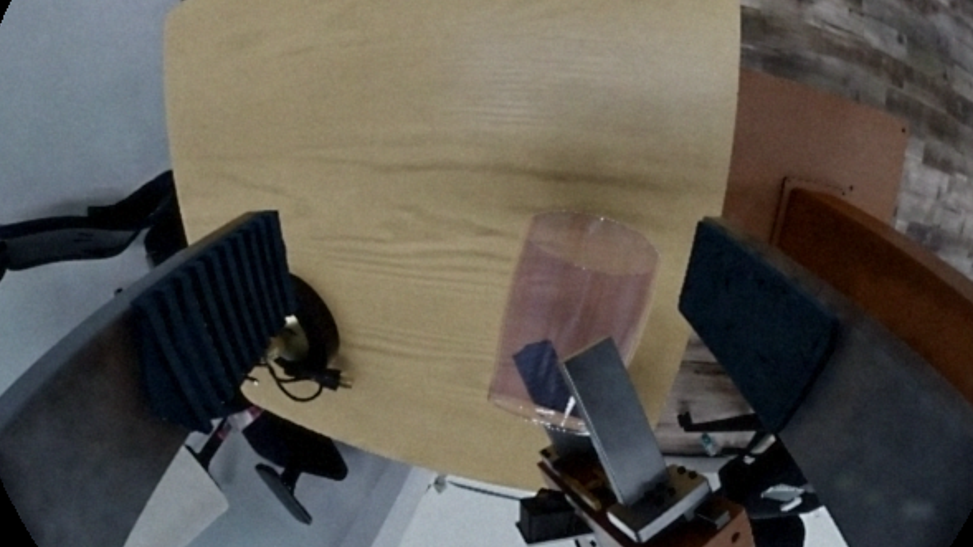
Q: How far is the pink cup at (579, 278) from the fingertips, broken down into sideways, up-down and forward-back (mm)? Answer in JSON. Positive means right and up and forward.
A: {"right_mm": 38, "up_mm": -38, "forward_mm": 67}
Q: Report the depth value at the surface at (628, 465). Give it in mm. Answer in JSON.
A: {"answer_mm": 127}
Q: What's the left-right separation from the fingertips to the surface at (440, 250) (mm)? Answer in JSON. Positive means right.
A: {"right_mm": -37}
Q: Would a 60 millimeters advance of the TCP along its approach vector fall short of the surface at (600, 349)? Answer in JSON.
A: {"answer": false}
Q: Depth estimate for the surface at (440, 250), please. Give it in mm. Answer in JSON.
A: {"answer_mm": 301}
